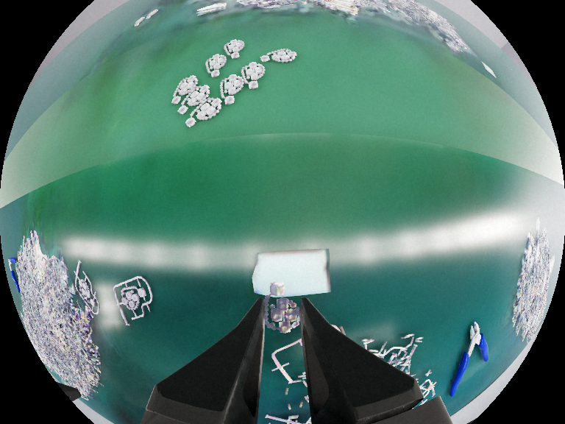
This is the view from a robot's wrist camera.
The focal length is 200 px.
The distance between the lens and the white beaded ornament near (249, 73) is 14 centimeters.
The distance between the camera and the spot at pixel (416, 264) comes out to 13 centimeters.
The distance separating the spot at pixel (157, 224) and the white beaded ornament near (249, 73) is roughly 15 centimeters.
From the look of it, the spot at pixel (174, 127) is 14 centimeters from the camera.
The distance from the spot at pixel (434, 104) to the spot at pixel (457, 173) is 8 centimeters.
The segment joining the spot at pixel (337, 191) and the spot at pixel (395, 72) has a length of 16 centimeters.
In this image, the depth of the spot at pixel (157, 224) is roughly 13 centimeters.
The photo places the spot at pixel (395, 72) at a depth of 15 centimeters.
